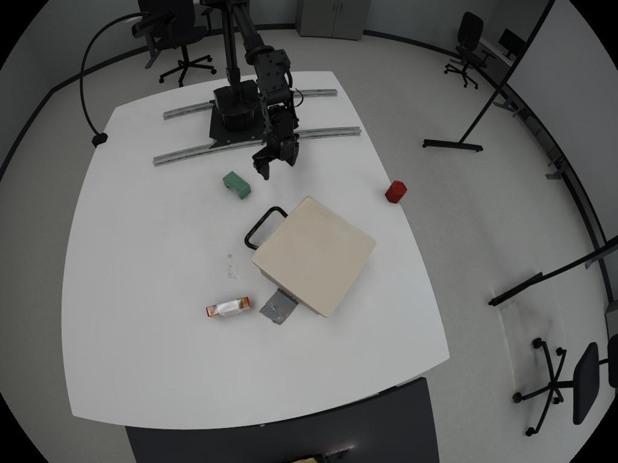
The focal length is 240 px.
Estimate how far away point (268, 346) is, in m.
0.40
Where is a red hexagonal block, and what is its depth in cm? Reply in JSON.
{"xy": [397, 194], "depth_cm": 52.3}
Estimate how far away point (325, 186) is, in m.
0.56
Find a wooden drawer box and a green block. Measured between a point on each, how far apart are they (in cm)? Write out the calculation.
Wooden drawer box: at (333, 248), depth ≈ 37.7 cm
Green block: at (237, 186), depth ≈ 49.5 cm
Offset in the image plane ≈ 22.9 cm
Depth offset = 49.5 - 37.7 = 11.8 cm
Straight-line distance = sqrt(offset in the image plane^2 + depth offset^2) = sqrt(22.9^2 + 11.8^2) = 25.8 cm
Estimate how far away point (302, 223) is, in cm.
39.0
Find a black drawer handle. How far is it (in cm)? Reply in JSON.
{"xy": [264, 218], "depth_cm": 45.5}
